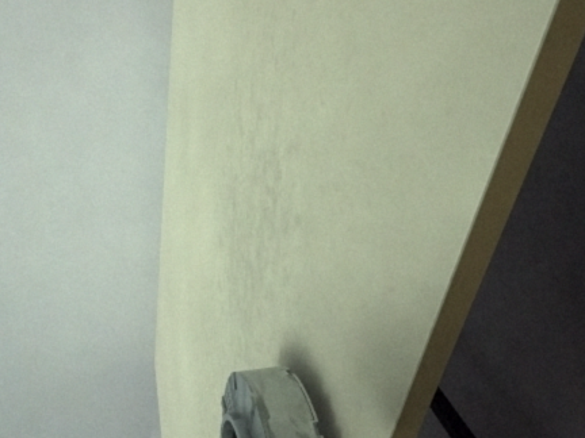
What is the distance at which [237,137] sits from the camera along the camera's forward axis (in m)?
0.385

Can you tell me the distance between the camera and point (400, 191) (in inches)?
6.83

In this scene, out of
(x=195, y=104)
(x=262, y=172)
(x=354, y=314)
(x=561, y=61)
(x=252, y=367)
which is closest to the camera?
(x=561, y=61)

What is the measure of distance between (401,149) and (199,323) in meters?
0.454

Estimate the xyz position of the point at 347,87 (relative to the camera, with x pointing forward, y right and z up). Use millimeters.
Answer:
(206, 24, 60)

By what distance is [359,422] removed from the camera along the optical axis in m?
0.209

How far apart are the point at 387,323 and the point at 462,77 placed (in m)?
0.095

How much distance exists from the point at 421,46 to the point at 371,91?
0.033 m

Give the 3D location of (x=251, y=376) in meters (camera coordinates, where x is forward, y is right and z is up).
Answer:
(0.246, -0.022, -0.081)

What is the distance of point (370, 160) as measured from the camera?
0.191 m

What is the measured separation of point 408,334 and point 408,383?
1.7 centimetres

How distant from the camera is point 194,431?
0.618 metres

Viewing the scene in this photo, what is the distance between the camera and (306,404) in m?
0.231

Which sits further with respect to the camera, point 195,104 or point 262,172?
point 195,104

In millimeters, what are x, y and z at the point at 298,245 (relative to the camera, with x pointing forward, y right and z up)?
(266, 3, -14)

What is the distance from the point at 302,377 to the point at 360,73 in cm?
16.8

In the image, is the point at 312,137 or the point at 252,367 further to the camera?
the point at 252,367

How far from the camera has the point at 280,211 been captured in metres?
0.291

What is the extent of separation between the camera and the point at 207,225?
51.2 cm

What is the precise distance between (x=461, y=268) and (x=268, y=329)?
0.629 ft

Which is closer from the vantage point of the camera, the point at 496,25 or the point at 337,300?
the point at 496,25

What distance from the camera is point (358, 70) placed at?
0.646 ft

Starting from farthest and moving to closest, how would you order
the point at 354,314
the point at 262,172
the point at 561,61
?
the point at 262,172, the point at 354,314, the point at 561,61
